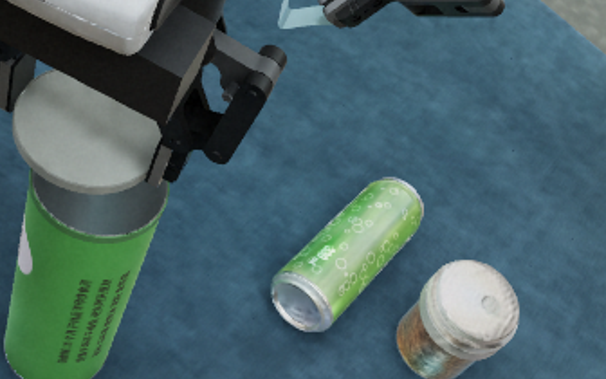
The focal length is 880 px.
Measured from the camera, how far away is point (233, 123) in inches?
14.77

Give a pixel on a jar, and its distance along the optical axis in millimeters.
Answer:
(412, 327), 675 millimeters

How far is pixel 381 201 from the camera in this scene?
0.704 metres

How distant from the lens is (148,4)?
0.242 meters

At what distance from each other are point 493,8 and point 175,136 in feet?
0.667

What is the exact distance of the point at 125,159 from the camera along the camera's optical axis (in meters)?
0.432

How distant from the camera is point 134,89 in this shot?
27.4 cm

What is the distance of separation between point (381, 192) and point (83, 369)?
10.60 inches

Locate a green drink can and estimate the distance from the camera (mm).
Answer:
(361, 257), 669 mm

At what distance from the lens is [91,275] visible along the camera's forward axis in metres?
0.469

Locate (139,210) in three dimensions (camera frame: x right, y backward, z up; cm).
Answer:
(-9.2, -51.3, -1.2)

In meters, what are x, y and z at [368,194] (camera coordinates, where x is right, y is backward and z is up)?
(0.053, -0.714, -0.004)

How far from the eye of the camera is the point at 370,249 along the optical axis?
676 millimetres

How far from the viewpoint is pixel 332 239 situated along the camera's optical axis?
0.671m
